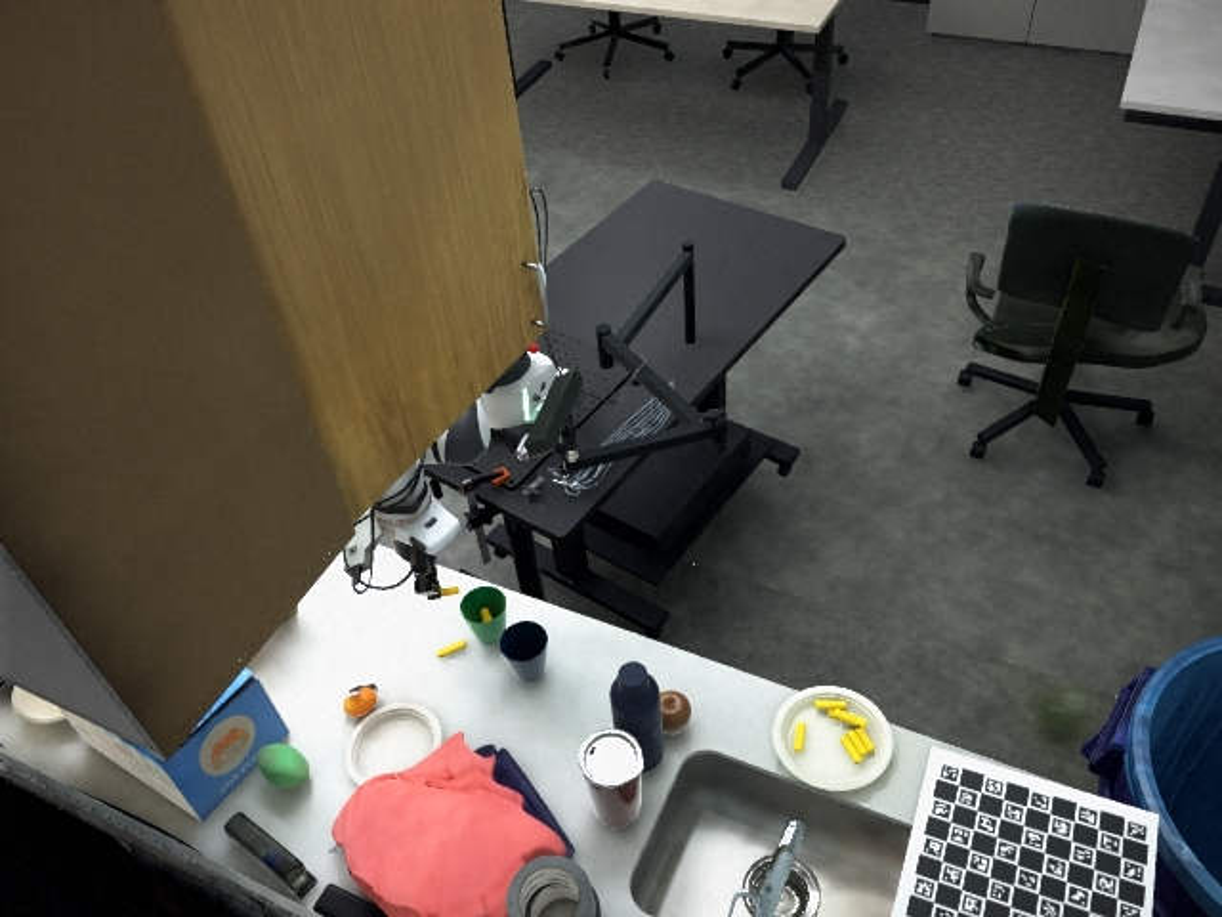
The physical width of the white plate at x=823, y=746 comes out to 0.6 ft.
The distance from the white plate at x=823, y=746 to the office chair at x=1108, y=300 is 5.3 ft.
